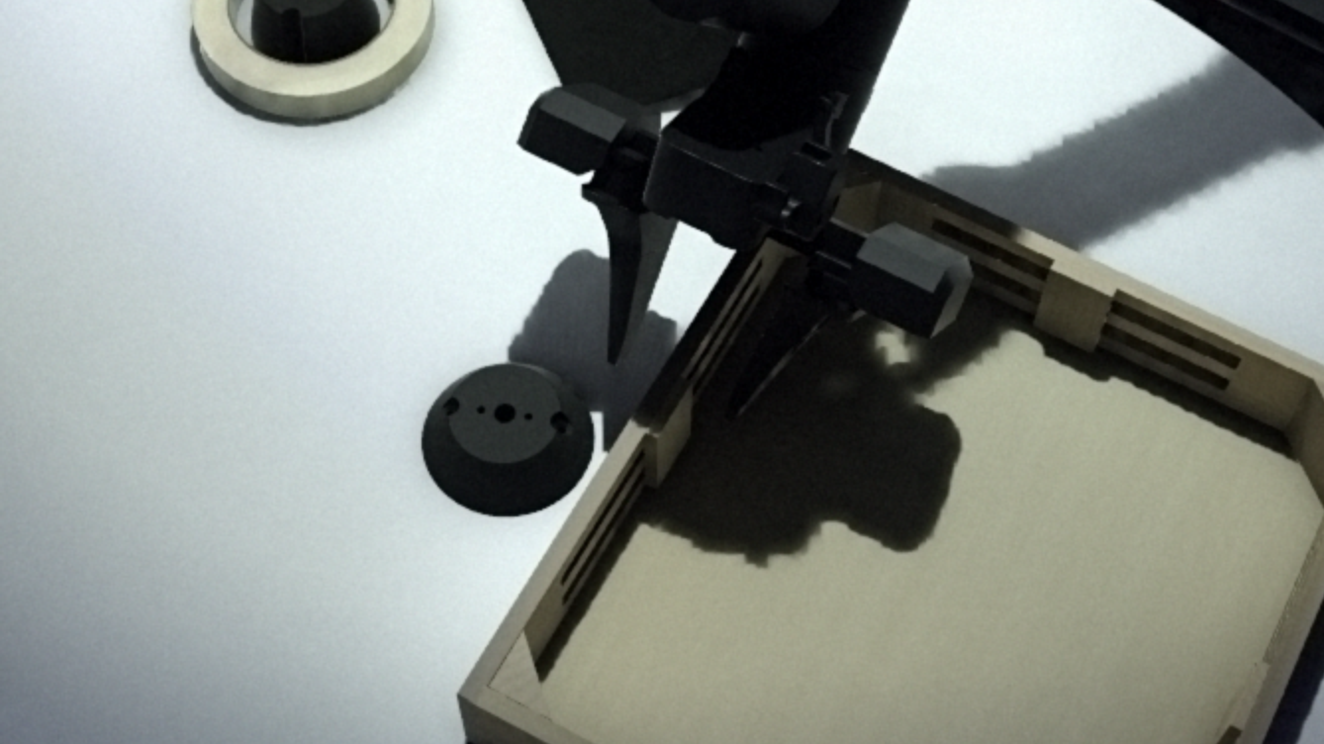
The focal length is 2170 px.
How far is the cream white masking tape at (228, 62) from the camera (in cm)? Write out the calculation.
Actual span ≈ 11.4 cm
Edges: (192, 12), (434, 12)
Span in the image = 434 - 192 = 242 px
Distance = focal length * actual span / span in the image = 2170 * 11.4 / 242 = 102.2 cm
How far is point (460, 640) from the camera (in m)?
0.894
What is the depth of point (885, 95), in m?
1.041
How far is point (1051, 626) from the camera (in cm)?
90.6
